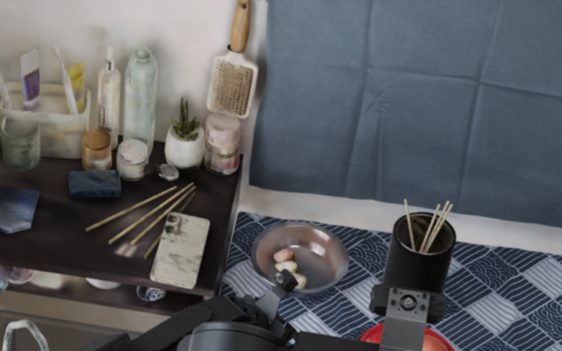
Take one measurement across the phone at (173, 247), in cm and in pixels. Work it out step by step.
Actual size ≈ 7.7 cm
Edges: (158, 244), (202, 255)
Apparent size = sqrt((202 - 158)^2 + (255 - 244)^2) = 45 px
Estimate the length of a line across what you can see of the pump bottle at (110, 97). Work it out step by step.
Actual size ≈ 4.0 cm
Edges: (97, 97), (119, 97)
Apparent size = 119 - 97 = 22 px
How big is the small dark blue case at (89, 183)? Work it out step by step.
Actual size ≈ 8.9 cm
Edges: (69, 184), (119, 183)
Apparent size = sqrt((119 - 69)^2 + (184 - 183)^2) = 50 px
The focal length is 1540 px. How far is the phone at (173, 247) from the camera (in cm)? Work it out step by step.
Distance = focal length * actual size / apparent size = 1540 * 7.7 / 45 = 263.5 cm
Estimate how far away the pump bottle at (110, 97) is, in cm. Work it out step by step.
Distance = focal length * actual size / apparent size = 1540 * 4.0 / 22 = 280.0 cm
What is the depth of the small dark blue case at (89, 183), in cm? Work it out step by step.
Distance = focal length * actual size / apparent size = 1540 * 8.9 / 50 = 274.1 cm
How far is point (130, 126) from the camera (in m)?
2.780
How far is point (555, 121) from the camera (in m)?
2.720
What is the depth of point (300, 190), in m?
2.908
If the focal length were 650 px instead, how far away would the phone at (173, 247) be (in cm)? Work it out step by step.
Distance = focal length * actual size / apparent size = 650 * 7.7 / 45 = 111.2 cm
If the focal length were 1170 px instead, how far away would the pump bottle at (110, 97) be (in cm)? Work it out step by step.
Distance = focal length * actual size / apparent size = 1170 * 4.0 / 22 = 212.7 cm
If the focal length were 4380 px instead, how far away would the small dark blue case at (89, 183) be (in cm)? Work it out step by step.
Distance = focal length * actual size / apparent size = 4380 * 8.9 / 50 = 779.6 cm
